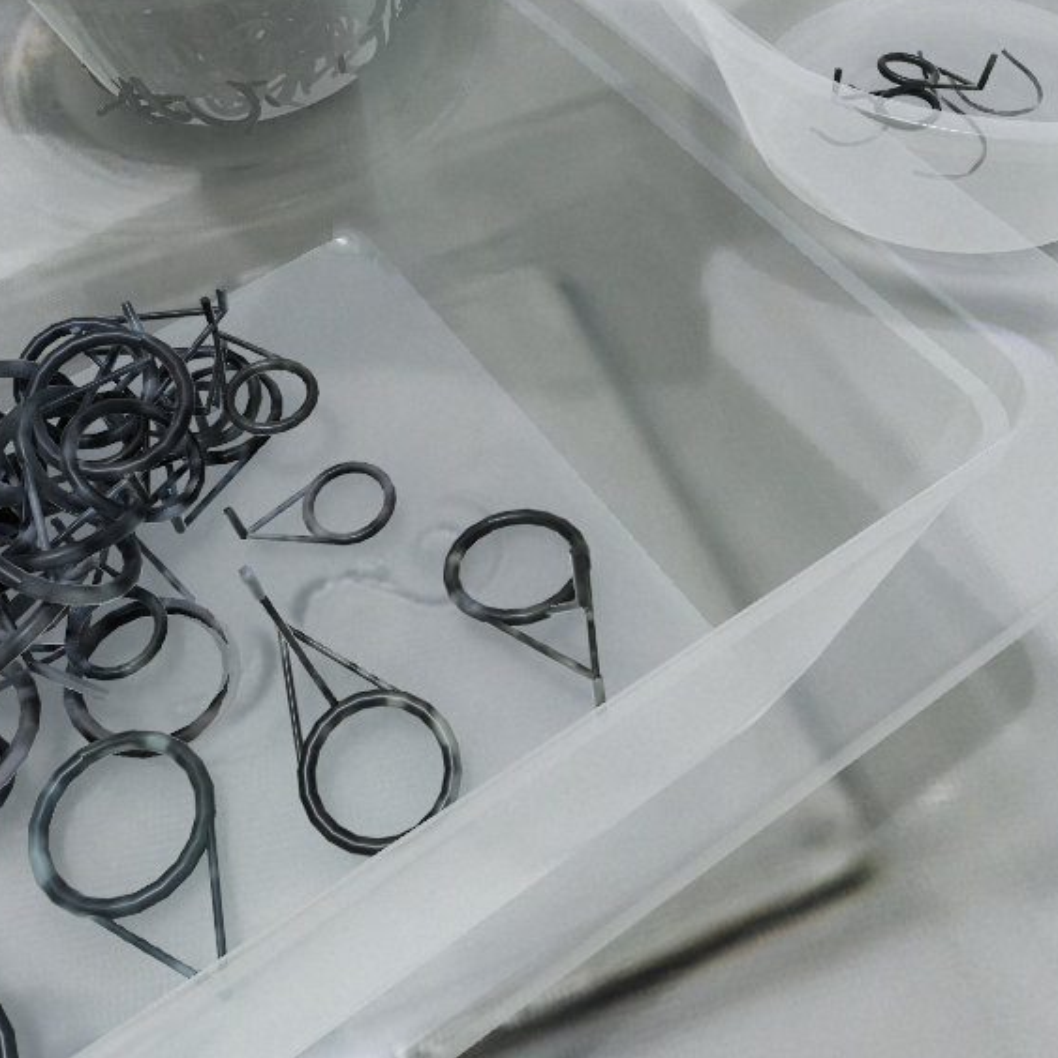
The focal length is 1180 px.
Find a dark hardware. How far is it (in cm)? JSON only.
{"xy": [42, 854], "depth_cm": 15.8}
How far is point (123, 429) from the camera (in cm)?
18.7
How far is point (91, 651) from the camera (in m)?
0.177
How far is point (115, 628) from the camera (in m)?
0.180
